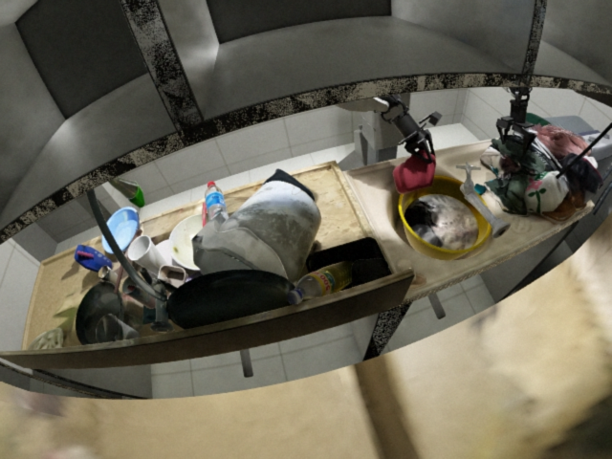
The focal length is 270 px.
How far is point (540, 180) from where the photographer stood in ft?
2.254

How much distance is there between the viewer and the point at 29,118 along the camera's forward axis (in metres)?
0.249

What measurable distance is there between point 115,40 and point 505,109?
267.8cm

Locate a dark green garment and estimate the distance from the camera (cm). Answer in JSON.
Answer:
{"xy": [516, 189], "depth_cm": 73.2}

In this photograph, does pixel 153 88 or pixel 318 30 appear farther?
pixel 318 30

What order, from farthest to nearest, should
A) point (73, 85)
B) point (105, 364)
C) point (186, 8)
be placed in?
point (105, 364), point (73, 85), point (186, 8)

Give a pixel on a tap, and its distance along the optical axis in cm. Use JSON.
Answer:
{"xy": [465, 187], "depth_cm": 54.8}

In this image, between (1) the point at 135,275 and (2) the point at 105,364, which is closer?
(1) the point at 135,275

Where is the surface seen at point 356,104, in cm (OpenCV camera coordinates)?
(14.3, -35.5, 69.9)

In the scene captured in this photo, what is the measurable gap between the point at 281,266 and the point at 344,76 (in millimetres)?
389

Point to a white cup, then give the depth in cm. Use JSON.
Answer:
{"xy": [152, 260], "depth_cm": 70.7}

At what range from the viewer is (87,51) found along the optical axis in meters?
0.280

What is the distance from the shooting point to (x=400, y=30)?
11.36 inches

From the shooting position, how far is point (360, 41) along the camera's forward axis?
10.03 inches

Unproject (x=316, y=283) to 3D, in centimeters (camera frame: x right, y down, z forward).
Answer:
(2.1, 10.5, 51.5)

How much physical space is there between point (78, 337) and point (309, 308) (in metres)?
0.787

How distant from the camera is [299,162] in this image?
93.95 inches

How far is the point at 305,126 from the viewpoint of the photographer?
2208 mm

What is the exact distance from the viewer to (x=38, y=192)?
184 millimetres

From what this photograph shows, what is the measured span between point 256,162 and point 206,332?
6.815ft
